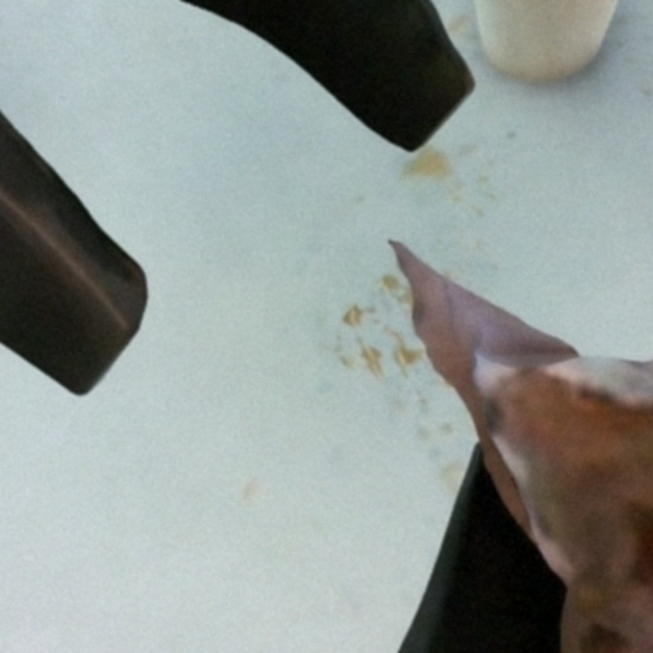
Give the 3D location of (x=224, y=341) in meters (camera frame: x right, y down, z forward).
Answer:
(-0.041, 0.006, 0.365)

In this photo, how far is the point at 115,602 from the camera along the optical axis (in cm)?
33.5

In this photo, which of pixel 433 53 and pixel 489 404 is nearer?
pixel 489 404

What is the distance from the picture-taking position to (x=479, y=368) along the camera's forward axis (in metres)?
0.141

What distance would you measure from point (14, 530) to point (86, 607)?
0.042 meters

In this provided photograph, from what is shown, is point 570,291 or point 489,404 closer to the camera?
point 489,404

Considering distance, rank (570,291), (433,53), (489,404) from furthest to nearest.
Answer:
1. (570,291)
2. (433,53)
3. (489,404)

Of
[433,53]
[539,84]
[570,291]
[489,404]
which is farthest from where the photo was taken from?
[539,84]

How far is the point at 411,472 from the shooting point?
336mm

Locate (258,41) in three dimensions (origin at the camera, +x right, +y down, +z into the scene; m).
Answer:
(-0.031, -0.130, 0.415)

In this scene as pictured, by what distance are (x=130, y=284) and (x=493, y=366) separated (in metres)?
0.056

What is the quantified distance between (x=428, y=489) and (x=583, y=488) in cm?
19.8

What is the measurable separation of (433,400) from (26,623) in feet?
0.558

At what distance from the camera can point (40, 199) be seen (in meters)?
0.110

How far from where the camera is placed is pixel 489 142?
379 mm

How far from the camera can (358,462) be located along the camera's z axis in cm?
34.0

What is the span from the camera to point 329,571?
1.077 feet

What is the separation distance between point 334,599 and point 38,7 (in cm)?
31.2

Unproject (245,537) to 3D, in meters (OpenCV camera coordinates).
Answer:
(-0.030, 0.077, 0.337)

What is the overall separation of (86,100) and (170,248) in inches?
3.59

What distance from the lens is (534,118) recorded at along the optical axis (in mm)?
380

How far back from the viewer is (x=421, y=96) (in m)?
0.188
